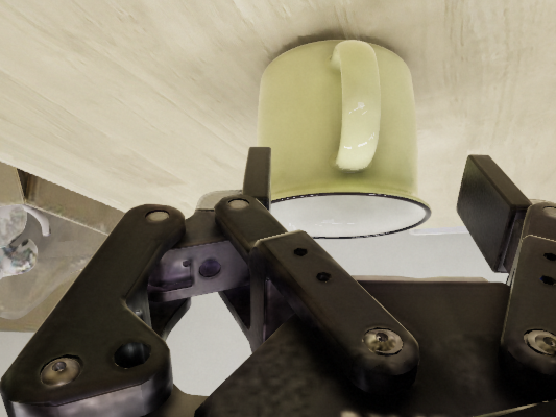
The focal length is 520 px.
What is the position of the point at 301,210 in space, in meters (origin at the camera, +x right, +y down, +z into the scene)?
(0.015, 0.001, 0.315)

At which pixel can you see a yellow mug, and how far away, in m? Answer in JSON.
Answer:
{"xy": [345, 93], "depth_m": 0.211}

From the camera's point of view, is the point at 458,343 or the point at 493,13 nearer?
the point at 458,343

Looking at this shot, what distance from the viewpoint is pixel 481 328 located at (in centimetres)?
9.2

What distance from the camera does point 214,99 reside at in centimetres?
33.2

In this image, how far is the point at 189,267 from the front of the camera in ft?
0.405

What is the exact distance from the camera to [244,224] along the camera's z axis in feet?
0.387

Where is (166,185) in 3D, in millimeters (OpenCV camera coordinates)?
(-106, -22, 503)

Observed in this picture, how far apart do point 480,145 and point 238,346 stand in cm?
145.3

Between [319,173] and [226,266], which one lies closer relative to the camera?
[226,266]

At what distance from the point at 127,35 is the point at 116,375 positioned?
225mm

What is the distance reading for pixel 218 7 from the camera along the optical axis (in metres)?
0.244

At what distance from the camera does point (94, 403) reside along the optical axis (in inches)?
3.05

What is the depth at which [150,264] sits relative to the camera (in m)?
0.107

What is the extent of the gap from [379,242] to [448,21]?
145.2 cm

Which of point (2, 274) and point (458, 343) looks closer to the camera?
point (458, 343)

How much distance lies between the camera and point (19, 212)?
4.693ft

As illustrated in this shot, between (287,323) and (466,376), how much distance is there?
0.102 feet
